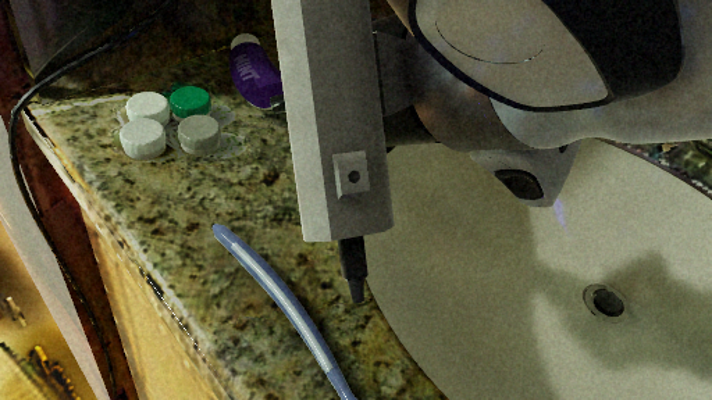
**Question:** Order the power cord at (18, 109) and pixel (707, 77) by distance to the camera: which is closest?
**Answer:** Pixel (707, 77)

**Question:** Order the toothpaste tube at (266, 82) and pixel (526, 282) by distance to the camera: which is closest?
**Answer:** The toothpaste tube at (266, 82)

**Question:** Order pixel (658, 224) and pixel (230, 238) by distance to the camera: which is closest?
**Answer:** Pixel (230, 238)

